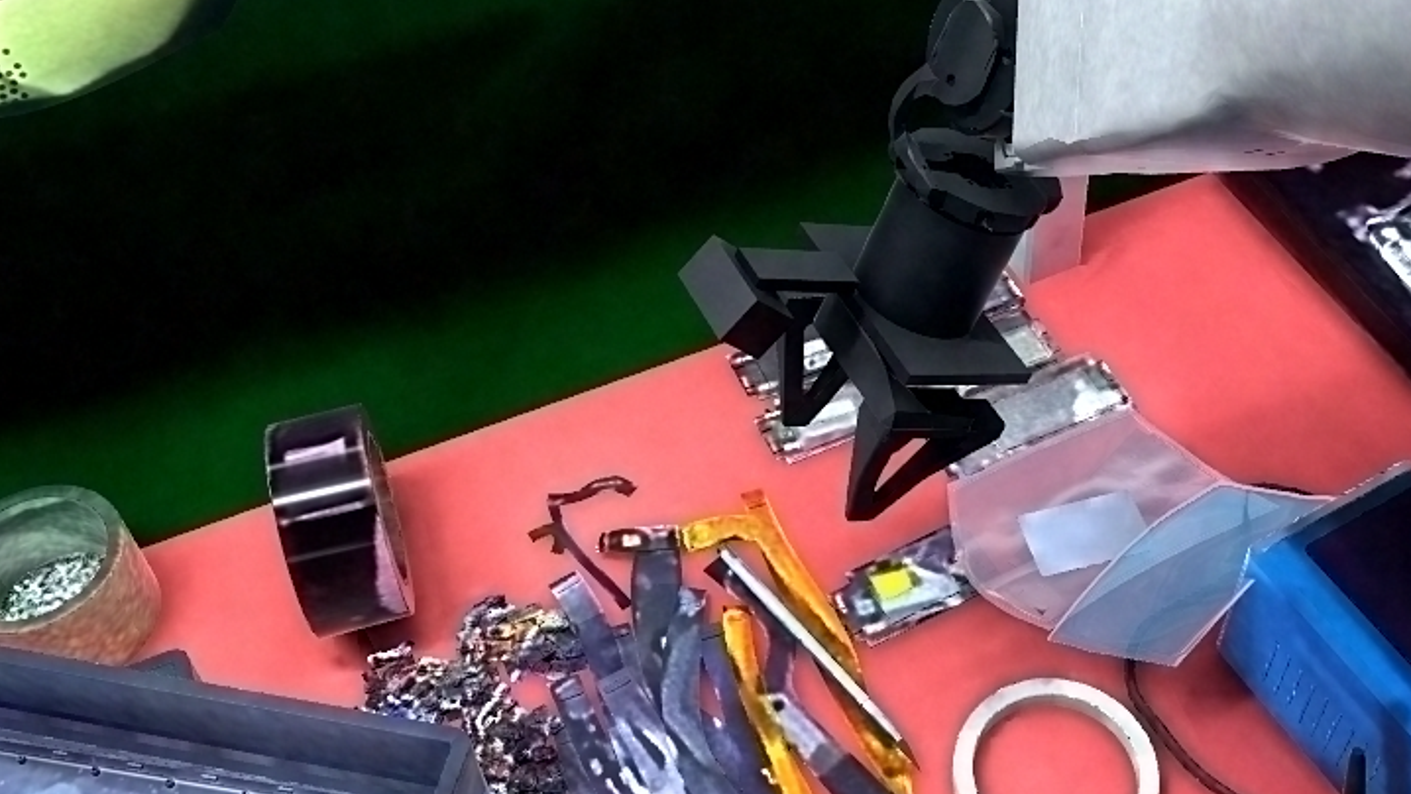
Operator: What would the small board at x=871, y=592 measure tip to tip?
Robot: About 0.074 meters.
